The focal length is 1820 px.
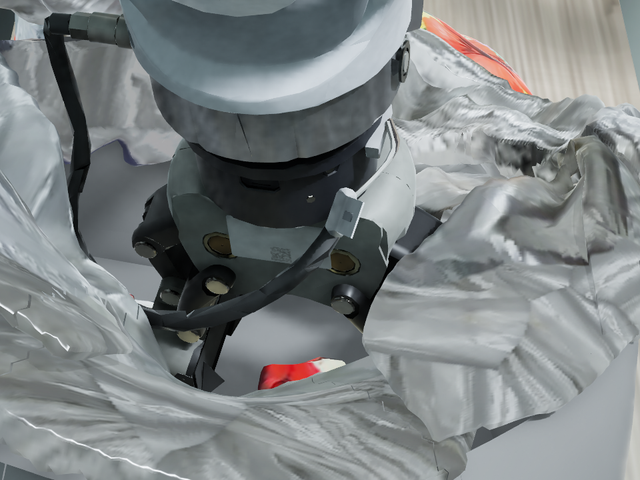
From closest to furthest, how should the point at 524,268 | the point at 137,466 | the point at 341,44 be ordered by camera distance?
the point at 137,466
the point at 341,44
the point at 524,268

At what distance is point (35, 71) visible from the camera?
689 mm

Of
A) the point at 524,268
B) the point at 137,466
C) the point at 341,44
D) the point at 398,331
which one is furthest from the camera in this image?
the point at 524,268

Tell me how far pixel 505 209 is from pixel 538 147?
9.3 cm

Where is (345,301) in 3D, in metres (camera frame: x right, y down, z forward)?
(0.008, 0.019, 0.581)

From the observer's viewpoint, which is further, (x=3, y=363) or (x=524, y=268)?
(x=524, y=268)

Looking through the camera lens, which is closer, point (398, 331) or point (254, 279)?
point (398, 331)

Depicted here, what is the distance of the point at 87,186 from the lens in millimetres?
734

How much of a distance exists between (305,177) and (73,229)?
7.0 centimetres

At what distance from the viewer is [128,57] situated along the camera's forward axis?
700 mm

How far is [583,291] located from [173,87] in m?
0.149

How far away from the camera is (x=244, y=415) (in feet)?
1.604

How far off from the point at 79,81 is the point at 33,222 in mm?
207

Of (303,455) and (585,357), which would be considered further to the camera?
(585,357)

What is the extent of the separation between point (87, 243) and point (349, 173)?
0.233 meters

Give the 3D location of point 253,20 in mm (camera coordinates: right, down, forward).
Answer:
(-19, -61, 508)

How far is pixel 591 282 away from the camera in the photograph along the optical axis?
0.571 meters

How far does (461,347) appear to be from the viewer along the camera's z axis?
0.528 m

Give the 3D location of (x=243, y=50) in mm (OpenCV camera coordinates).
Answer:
(-21, -52, 500)

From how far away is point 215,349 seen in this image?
2.130 ft

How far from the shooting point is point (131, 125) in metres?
0.717

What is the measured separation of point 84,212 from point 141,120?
0.167 ft

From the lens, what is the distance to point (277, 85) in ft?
1.620
